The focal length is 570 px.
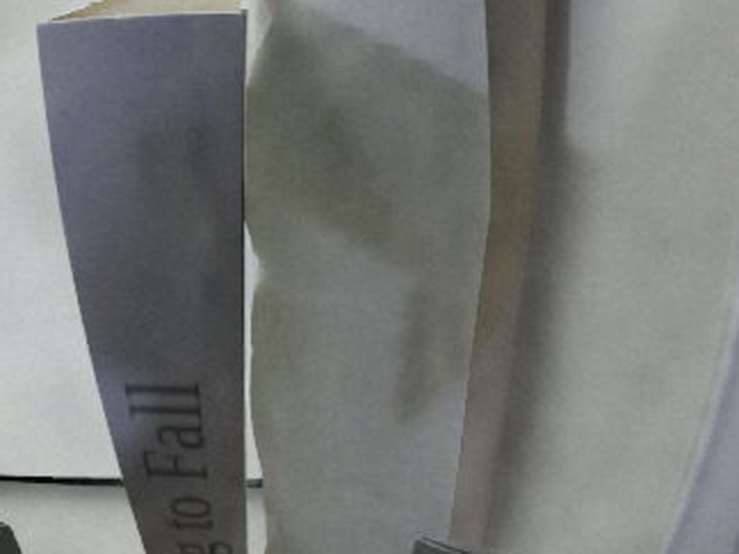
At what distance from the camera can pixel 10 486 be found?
1.760 ft

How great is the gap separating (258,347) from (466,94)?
0.084 meters

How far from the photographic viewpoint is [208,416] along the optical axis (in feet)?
0.216

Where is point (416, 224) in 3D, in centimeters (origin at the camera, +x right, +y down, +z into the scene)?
(0.9, -1.0, 10.7)

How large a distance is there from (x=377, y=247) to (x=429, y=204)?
14 mm

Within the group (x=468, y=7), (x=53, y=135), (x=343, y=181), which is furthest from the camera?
(x=343, y=181)

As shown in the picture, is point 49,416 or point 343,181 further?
point 49,416

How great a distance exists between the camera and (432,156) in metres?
0.101

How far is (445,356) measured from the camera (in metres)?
0.113

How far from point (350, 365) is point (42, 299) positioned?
0.475 metres

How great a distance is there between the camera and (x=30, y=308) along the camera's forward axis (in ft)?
1.578

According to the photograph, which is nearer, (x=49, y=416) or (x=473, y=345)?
(x=473, y=345)

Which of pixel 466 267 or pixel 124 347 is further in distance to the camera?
pixel 466 267

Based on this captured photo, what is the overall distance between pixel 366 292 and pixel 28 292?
48.7cm

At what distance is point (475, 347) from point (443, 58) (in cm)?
5.6

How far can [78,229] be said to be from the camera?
0.162ft

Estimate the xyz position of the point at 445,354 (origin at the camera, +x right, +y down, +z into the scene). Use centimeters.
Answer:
(1.6, 1.5, 11.3)

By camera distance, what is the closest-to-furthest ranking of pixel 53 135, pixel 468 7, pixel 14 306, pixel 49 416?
1. pixel 53 135
2. pixel 468 7
3. pixel 14 306
4. pixel 49 416

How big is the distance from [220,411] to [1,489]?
659 millimetres

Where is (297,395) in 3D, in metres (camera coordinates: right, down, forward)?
(-0.017, 0.028, 0.132)

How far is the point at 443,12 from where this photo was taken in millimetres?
91

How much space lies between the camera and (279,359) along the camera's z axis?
0.445 feet

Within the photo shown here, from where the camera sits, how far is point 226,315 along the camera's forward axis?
0.058 meters
